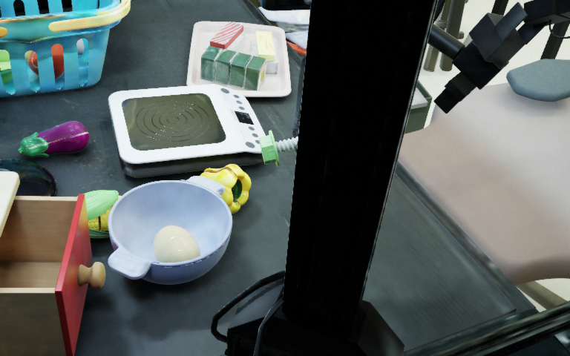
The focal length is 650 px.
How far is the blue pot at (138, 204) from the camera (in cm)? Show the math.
True size ~ 12.0 cm
Edge pixels: (108, 230), (231, 230)
Size in pixels = 231 - 108 = 123 px
Depth = focal length * true size / size in pixels = 650 * 12.0 / 123 = 63.4 cm
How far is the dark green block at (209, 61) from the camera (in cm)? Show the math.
True size ~ 5.0 cm
Edge pixels: (205, 79), (213, 46)
Size in pixels = sqrt((213 - 205)**2 + (79 - 46)**2) = 34 px
Depth = focal length * true size / size in pixels = 650 * 5.0 / 34 = 95.6 cm
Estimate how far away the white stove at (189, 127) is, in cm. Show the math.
True size ~ 18.6 cm
Edge pixels: (114, 136), (258, 119)
Size in pixels = sqrt((258 - 114)**2 + (136 - 119)**2) = 145 px
Depth = focal length * true size / size in pixels = 650 * 18.6 / 145 = 83.4 cm
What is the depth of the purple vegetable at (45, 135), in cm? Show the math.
True size ~ 7.3 cm
Edge pixels: (20, 143), (83, 125)
Size in pixels = sqrt((83 - 20)**2 + (143 - 125)**2) = 66 px
Depth = focal length * true size / size in pixels = 650 * 7.3 / 66 = 71.9 cm
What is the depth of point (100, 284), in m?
0.56
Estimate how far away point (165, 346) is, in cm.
58.6
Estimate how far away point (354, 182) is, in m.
0.27
